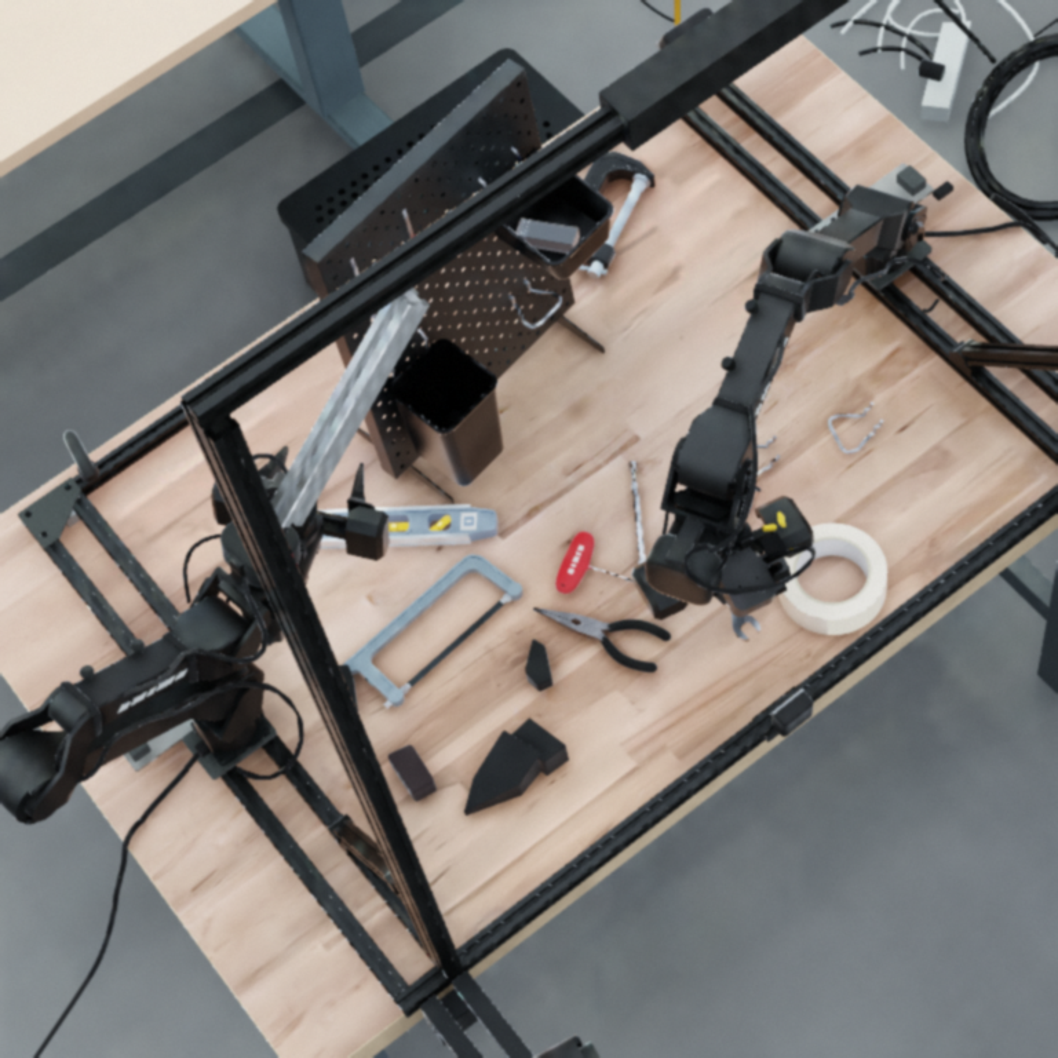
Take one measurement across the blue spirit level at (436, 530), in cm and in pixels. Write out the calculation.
Real span ≈ 4.5 cm
Opposite edges: (436, 505), (437, 545)
Span in the image = √((437 − 436)² + (545 − 505)²) = 40 px
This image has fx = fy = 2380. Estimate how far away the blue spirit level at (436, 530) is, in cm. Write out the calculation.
Distance = focal length × real span ÷ span in the image = 2380 × 4.5 ÷ 40 = 267.8 cm
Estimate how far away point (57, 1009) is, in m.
3.232
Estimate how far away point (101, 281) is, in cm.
382.0
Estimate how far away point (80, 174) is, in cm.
393.2
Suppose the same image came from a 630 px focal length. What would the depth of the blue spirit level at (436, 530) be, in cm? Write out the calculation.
Distance = focal length × real span ÷ span in the image = 630 × 4.5 ÷ 40 = 70.9 cm
